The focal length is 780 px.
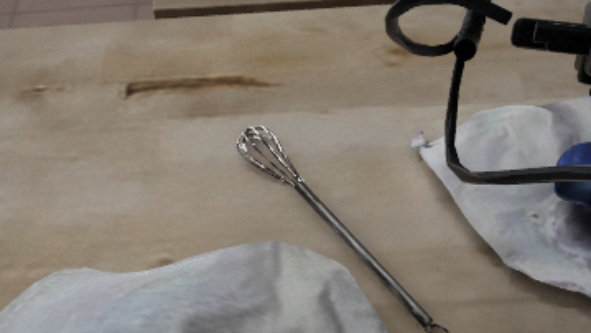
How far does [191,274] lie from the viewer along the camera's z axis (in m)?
0.341

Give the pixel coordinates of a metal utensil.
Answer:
(395,287)

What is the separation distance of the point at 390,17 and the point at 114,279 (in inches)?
6.47

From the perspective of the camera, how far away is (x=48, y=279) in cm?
34.0

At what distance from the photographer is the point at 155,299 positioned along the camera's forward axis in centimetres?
31.0

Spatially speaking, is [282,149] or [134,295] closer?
[134,295]

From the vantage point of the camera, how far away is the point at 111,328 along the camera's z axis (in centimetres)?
29.3

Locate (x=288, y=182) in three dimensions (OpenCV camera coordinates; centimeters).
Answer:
(-0.4, 0.9, 44.3)

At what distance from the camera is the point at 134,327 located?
0.295 metres

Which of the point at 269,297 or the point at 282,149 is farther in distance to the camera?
the point at 282,149

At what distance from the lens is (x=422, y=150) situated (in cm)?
43.6

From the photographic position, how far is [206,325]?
30.4 centimetres

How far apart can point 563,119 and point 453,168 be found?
19.3 centimetres

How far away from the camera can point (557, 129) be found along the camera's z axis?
0.436 meters

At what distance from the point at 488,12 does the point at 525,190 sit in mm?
211

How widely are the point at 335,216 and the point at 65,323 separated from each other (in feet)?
0.559

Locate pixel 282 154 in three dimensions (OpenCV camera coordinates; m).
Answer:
(-0.007, -0.007, 0.449)

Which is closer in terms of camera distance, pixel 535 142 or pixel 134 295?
pixel 134 295
